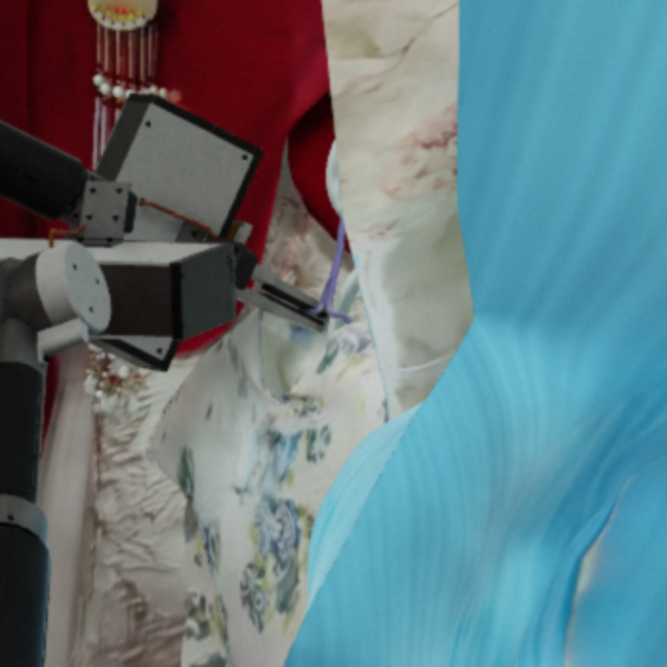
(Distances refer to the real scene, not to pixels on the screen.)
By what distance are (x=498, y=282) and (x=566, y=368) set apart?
0.201 feet

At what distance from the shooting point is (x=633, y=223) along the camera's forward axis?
2.873 metres

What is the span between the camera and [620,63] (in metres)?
2.837

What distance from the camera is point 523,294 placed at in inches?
114.71

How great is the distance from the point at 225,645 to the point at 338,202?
33.5cm

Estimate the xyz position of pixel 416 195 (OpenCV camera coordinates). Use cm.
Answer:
(4.7, -7.8, 305.8)

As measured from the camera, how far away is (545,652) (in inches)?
120.27

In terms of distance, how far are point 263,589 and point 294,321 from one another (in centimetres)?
17.4

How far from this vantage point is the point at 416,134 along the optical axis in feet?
9.984

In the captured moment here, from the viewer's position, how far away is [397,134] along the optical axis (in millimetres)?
3043

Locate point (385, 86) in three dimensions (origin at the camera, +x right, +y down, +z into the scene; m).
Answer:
(0.029, -0.137, 3.033)

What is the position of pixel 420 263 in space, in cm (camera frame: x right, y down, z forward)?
(4.9, -3.9, 308.1)

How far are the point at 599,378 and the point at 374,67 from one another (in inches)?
9.08

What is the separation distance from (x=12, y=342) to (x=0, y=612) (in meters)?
0.187

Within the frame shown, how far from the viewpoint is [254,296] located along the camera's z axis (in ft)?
11.233

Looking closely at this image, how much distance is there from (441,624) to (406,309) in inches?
10.57

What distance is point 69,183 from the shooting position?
11.016 ft

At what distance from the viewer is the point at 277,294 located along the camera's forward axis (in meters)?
3.438
